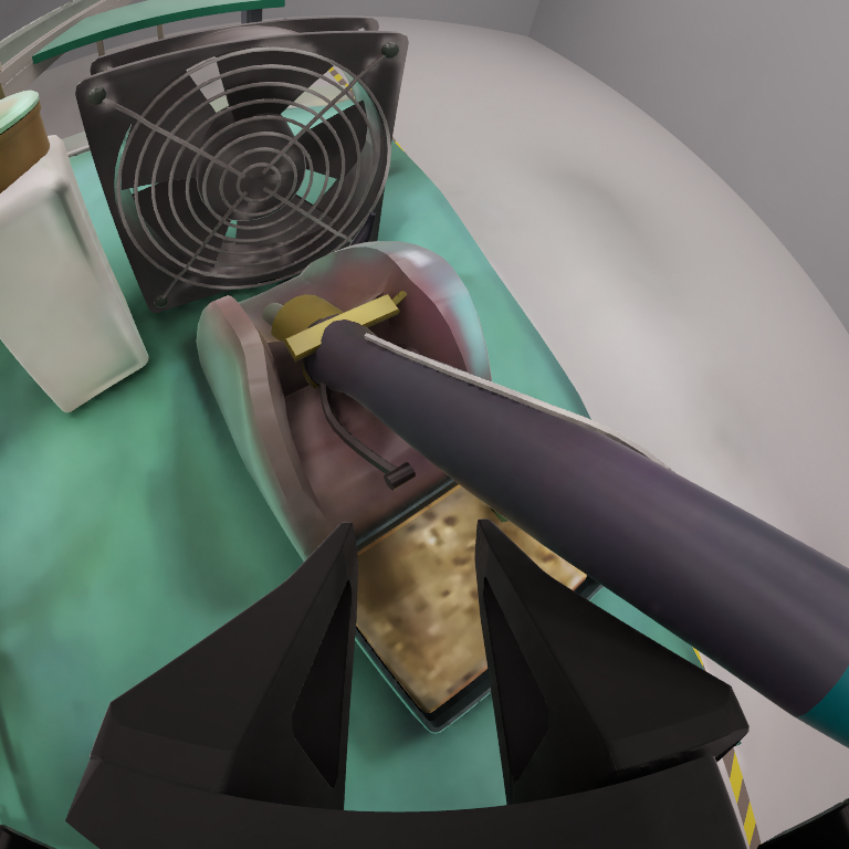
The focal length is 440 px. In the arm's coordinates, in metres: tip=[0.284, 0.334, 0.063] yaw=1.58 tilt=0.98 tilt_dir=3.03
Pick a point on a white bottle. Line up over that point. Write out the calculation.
White bottle: at (42, 322)
Going straight down, the gripper lands at: (404, 555)
Offset right in the picture: about -0.137 m
Offset up in the picture: about 0.066 m
Picture right, in the arm's axes = (cos(yaw), sin(yaw)) = (cos(1.58), sin(1.58)) = (-0.009, 1.000)
Picture up, in the arm's axes = (-sin(yaw), cos(yaw)) = (-1.000, -0.009)
Move = offset right * picture right + offset up * picture up = -0.137 * (-0.009, 1.000) + 0.066 * (-1.000, -0.009) = (-0.065, -0.138) m
Target = tip + move = (0.284, 0.334) + (-0.065, -0.138) = (0.219, 0.196) m
Distance to move = sqrt((-0.065)^2 + (-0.138)^2) = 0.153 m
Lined up to begin with (within 0.02 m)? 0.153 >= 0.02, so no
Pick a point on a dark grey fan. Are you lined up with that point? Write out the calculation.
Dark grey fan: at (216, 161)
Going straight down, the gripper lands at: (404, 555)
Offset right in the picture: about -0.080 m
Offset up in the picture: about 0.131 m
Picture right, in the arm's axes = (cos(yaw), sin(yaw)) = (cos(1.58), sin(1.58)) = (-0.009, 1.000)
Picture up, in the arm's axes = (-sin(yaw), cos(yaw)) = (-1.000, -0.009)
Move = offset right * picture right + offset up * picture up = -0.080 * (-0.009, 1.000) + 0.131 * (-1.000, -0.009) = (-0.130, -0.081) m
Target = tip + move = (0.284, 0.334) + (-0.130, -0.081) = (0.154, 0.253) m
Distance to move = sqrt((-0.130)^2 + (-0.081)^2) = 0.153 m
Lined up (within 0.02 m)? 0.153 >= 0.02, so no
